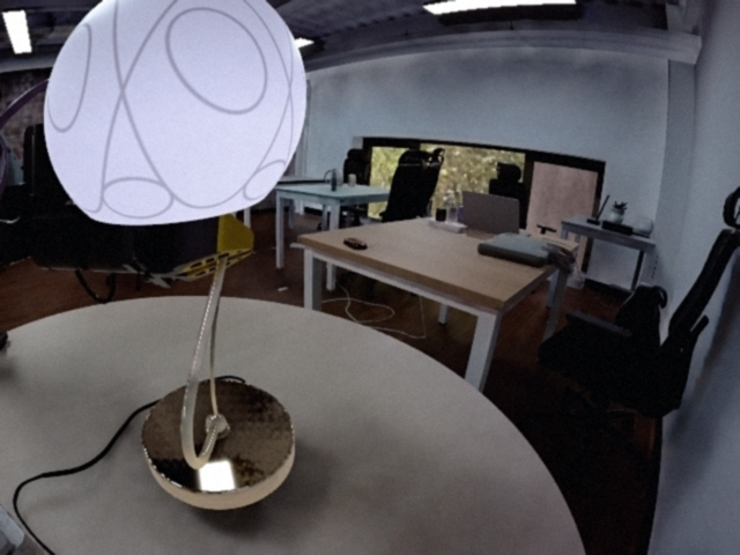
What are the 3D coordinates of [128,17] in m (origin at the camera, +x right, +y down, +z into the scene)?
(-0.086, -0.093, 0.084)

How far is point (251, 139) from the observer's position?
12.7 cm

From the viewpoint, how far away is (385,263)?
1066 mm

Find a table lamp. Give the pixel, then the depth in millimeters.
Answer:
(115, 84), 88 millimeters

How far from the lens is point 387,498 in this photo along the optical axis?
319 millimetres

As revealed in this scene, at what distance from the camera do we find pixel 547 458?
1238 millimetres

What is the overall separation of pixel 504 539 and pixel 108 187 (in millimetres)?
400

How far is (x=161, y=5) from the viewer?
88 millimetres

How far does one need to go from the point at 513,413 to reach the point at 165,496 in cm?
159.4

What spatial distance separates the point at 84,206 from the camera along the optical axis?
0.119m

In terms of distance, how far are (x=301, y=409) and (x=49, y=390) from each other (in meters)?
0.398

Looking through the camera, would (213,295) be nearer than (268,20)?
No

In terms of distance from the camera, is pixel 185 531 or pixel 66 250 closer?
pixel 66 250

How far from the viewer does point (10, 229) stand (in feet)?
0.635

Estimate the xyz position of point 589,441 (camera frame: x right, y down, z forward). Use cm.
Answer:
(86.7, 64.7, 113.7)

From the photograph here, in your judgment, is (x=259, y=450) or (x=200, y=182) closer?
(x=200, y=182)

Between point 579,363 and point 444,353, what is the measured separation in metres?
1.008

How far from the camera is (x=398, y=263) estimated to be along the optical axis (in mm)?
1073
